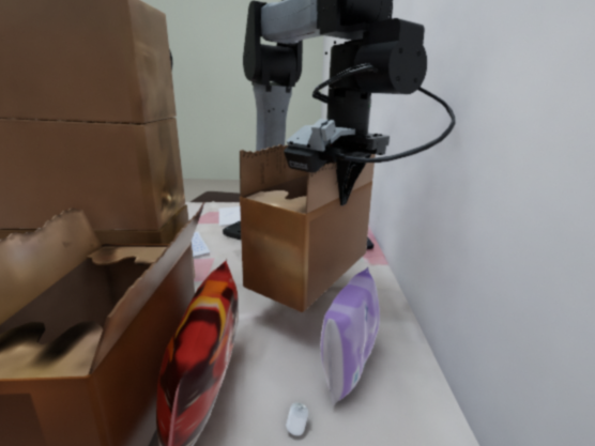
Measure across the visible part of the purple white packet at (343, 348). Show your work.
Physical size ~ 15.0 cm
Opposite edges: (330, 392), (368, 269)
Size in the image = sqrt((368 - 330)**2 + (392 - 269)**2) = 129 px
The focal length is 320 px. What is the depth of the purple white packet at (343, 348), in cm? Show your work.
Distance from the camera = focal length * physical size / size in the image = 320 * 15.0 / 129 = 37.2 cm
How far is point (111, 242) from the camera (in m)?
0.44
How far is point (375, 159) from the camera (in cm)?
33.7
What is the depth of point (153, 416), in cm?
31.8
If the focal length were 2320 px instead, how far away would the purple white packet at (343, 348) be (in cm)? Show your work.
Distance from the camera = focal length * physical size / size in the image = 2320 * 15.0 / 129 = 269.8 cm
